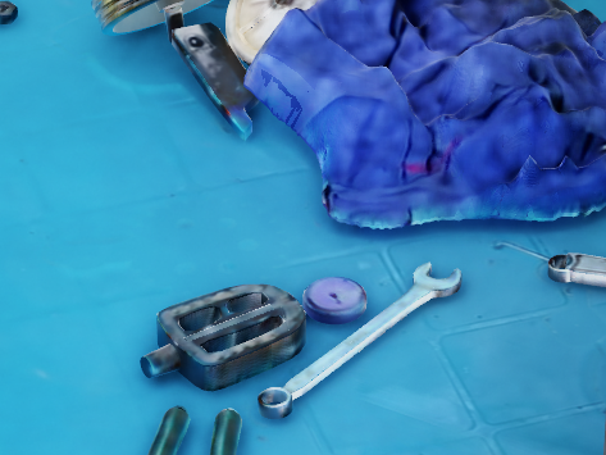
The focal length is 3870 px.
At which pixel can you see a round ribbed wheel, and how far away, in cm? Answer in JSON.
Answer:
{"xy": [168, 3], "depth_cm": 255.6}

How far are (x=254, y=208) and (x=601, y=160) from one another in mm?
220

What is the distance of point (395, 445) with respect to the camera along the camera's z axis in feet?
7.397

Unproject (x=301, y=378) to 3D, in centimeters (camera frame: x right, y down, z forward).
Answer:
(-0.1, 9.0, 229.2)

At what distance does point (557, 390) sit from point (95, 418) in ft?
0.900

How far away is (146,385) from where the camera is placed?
230.0 centimetres

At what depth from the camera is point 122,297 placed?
2369 mm

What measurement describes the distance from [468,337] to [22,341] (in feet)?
0.883

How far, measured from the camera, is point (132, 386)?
229.9 cm

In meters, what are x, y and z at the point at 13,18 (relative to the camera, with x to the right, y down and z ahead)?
(-0.195, -0.141, 2.614)

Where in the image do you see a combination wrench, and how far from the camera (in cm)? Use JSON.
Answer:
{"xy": [393, 313], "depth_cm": 234.3}

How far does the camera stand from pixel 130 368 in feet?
7.589

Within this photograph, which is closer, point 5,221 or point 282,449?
point 282,449

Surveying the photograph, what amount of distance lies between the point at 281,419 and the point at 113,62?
1.286 ft

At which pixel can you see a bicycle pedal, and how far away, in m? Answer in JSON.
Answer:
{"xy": [235, 337], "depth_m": 2.311}

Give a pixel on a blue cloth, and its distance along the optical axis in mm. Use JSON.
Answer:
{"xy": [443, 137], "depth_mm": 2429}

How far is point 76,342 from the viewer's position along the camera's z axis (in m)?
2.333

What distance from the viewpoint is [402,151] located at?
2.436 m

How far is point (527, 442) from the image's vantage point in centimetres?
225.6
